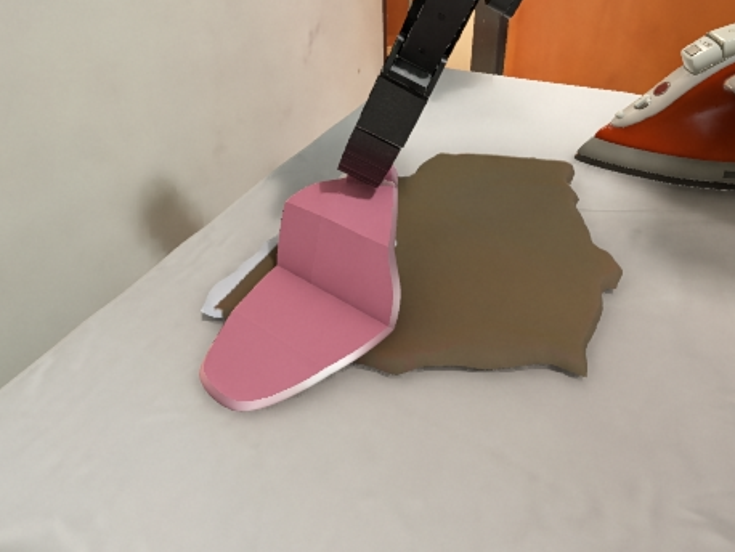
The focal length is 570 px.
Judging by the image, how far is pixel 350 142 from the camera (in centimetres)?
29.6

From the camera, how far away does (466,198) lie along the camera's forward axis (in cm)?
42.8

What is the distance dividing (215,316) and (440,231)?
0.523ft

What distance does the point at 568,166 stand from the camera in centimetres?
45.8

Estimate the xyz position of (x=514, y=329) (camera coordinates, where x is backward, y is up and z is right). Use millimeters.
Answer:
(-328, -31, 84)

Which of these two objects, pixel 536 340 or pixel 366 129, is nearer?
pixel 366 129

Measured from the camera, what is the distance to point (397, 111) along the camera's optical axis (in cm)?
27.8

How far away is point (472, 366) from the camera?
31.5 cm

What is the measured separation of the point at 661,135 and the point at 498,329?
247mm

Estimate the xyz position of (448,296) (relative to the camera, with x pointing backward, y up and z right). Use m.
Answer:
(-0.350, -0.012, 0.050)

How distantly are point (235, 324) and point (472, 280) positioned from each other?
14.7 cm

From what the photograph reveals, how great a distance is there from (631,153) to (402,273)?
24.0cm

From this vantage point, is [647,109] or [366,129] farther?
[647,109]

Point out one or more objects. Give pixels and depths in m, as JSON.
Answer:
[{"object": "pink folded cloth", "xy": [310, 294], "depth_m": 0.348}]

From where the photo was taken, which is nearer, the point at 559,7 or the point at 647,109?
the point at 647,109

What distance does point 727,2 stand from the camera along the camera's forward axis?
1.248 meters

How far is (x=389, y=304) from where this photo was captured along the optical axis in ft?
1.062

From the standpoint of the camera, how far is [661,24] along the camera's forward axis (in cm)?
137.4
